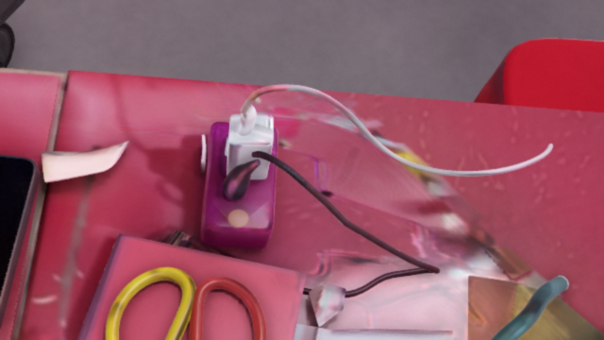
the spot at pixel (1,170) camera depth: 672 millimeters
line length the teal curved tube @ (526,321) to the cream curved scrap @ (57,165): 384 millimeters
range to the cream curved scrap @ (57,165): 679 millimeters
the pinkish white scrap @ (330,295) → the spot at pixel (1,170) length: 278 millimeters
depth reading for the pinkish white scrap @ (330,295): 652 millimeters
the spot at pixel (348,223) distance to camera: 626 millimeters
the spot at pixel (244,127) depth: 618 millimeters
